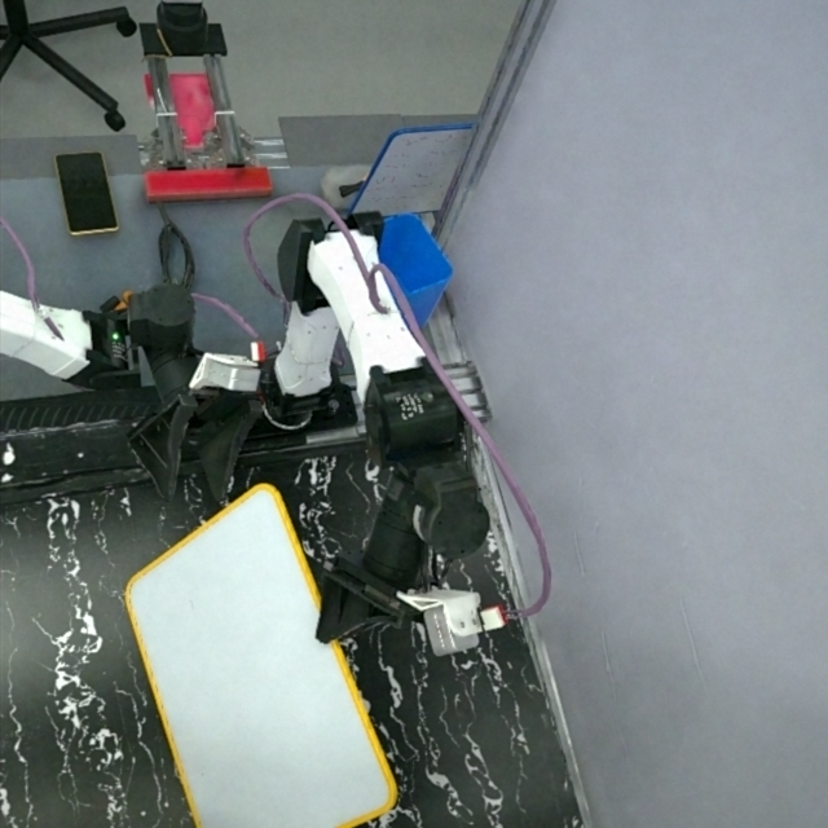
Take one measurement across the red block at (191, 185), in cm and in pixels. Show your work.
Real span ~ 20.0 cm
Opposite edges: (145, 188), (270, 181)
Apparent span = sqrt((270 - 145)**2 + (188 - 181)**2) = 125 px
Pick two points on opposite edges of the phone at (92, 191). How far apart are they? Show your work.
Real span ~ 7.7 cm
Opposite edges: (61, 198), (111, 188)
Apparent span = sqrt((111 - 61)**2 + (198 - 188)**2) = 51 px
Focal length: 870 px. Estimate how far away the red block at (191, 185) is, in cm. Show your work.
Depth = focal length * real span / apparent span = 870 * 20.0 / 125 = 139.2 cm
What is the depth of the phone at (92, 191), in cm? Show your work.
Depth = focal length * real span / apparent span = 870 * 7.7 / 51 = 131.4 cm
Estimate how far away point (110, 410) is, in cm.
122.8
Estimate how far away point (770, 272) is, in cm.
77.7
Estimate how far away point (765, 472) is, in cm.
81.2
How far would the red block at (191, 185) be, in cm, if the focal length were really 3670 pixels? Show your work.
Depth = focal length * real span / apparent span = 3670 * 20.0 / 125 = 587.2 cm
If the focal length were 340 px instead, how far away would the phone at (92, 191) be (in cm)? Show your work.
Depth = focal length * real span / apparent span = 340 * 7.7 / 51 = 51.3 cm
